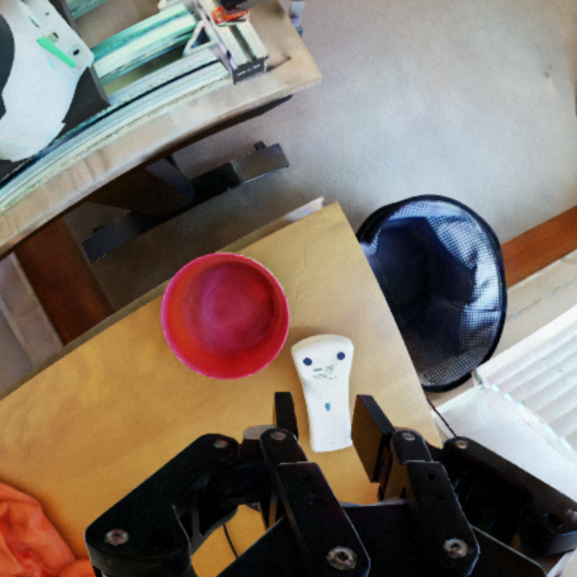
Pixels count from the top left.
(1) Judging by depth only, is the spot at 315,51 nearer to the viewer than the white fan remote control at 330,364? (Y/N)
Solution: N
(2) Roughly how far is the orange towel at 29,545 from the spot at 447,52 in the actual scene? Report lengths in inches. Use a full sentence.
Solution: Measured point to point, the orange towel at 29,545 and the spot at 447,52 are 65.4 inches apart.
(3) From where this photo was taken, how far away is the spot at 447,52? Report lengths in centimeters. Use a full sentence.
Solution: Relative to the camera, the spot at 447,52 sits at a depth of 110.8 centimeters.
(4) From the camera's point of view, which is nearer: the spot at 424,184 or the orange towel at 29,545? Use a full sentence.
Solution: Of the spot at 424,184 and the orange towel at 29,545, the lower depth value goes to the orange towel at 29,545.
